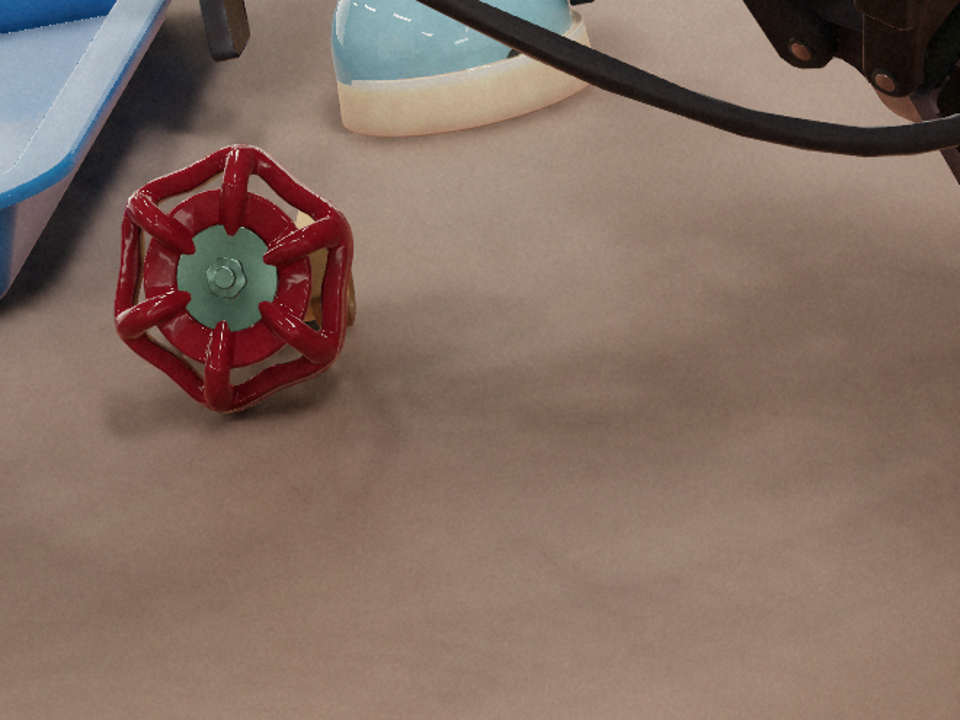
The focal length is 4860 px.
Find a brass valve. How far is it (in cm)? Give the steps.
Pixel: (248, 269)
Edge pixels: (117, 333), (348, 224)
Apparent span = √((348 - 117)² + (333 - 224)²) = 255 px
True span ≈ 5.3 cm
Distance from the camera = focal length · true span / apparent span = 4860 · 5.3 / 255 = 101.0 cm
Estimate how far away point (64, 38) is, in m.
1.37
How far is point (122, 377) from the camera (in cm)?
104.9
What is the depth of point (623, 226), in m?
1.08
